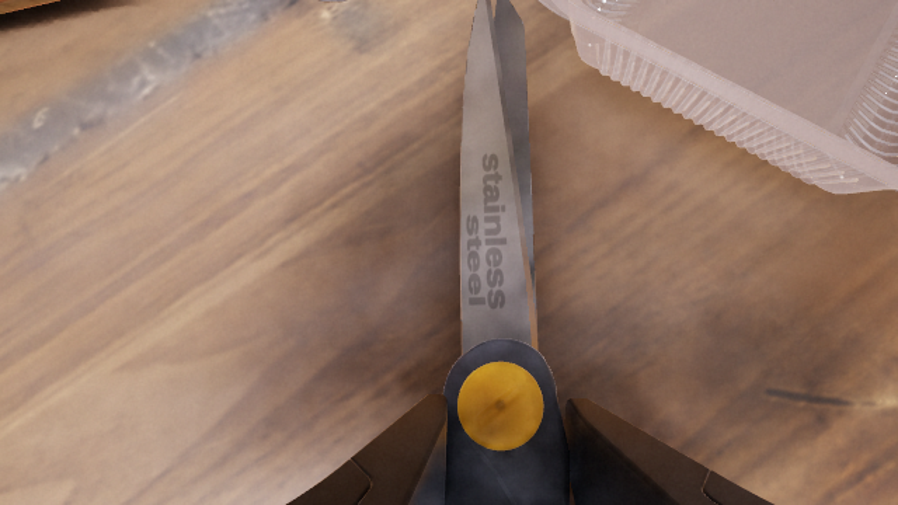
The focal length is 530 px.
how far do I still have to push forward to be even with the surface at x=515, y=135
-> 0.023 m
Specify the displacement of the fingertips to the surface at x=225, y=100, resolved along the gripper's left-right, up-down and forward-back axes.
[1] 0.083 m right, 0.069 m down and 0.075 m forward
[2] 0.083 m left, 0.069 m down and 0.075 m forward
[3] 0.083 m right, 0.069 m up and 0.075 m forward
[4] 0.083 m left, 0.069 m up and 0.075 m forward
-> 4
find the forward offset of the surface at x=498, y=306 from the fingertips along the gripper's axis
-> 0.005 m
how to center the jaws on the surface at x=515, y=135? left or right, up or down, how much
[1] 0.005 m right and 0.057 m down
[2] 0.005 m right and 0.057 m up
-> 2
